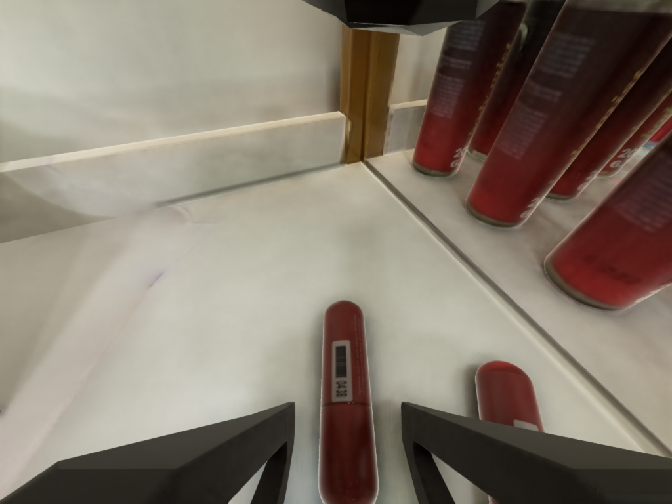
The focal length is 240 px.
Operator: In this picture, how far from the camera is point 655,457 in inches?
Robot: 1.3 inches.
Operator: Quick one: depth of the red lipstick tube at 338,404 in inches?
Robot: 3.7 inches.
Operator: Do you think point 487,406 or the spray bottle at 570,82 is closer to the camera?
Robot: Point 487,406.
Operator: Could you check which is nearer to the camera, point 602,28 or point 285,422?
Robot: Point 285,422.
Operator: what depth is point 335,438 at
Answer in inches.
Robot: 3.4 inches.
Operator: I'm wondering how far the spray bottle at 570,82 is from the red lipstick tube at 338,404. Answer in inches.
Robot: 7.5 inches.
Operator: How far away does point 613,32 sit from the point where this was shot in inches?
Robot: 4.2 inches.
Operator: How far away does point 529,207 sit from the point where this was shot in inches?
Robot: 6.9 inches.
